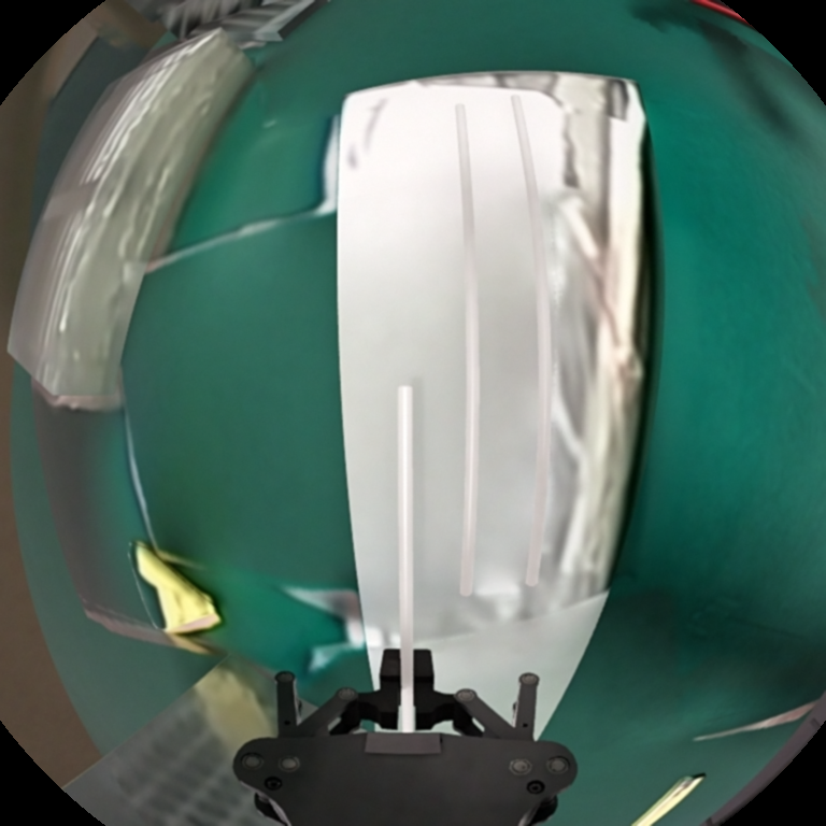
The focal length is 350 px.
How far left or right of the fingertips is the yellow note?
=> 160 mm left
